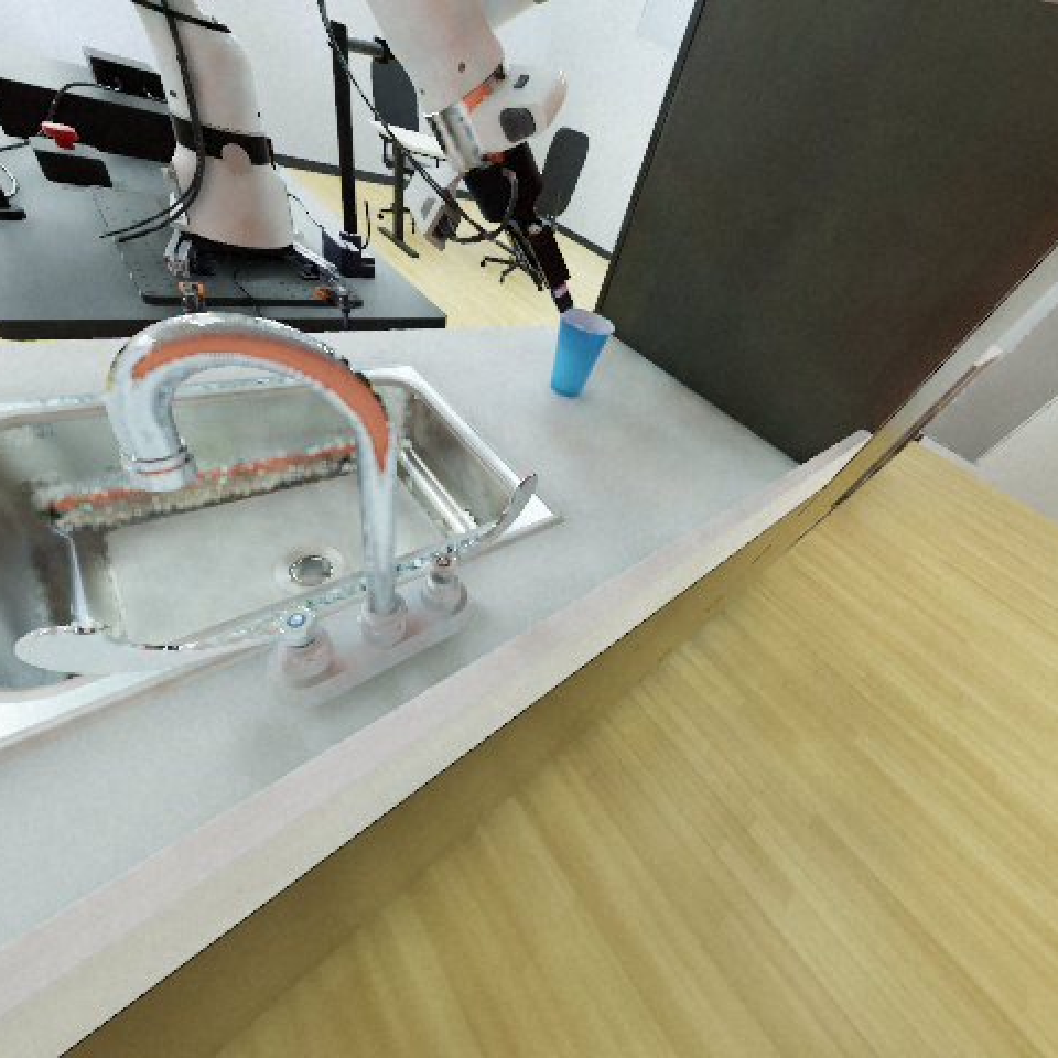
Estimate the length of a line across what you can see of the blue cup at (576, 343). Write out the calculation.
Actual span ≈ 13.5 cm
Edge pixels: (552, 389), (593, 313)
Span in pixels = √((593 - 552)² + (389 - 313)²) = 86 px
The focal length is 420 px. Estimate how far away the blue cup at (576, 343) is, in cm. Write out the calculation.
Depth = focal length · actual span / span in pixels = 420 · 13.5 / 86 = 65.9 cm
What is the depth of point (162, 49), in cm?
52.5
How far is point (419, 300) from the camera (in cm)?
85.3
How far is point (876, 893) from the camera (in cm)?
110.6
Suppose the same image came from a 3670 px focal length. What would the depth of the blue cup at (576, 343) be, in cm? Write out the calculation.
Depth = focal length · actual span / span in pixels = 3670 · 13.5 / 86 = 576.1 cm
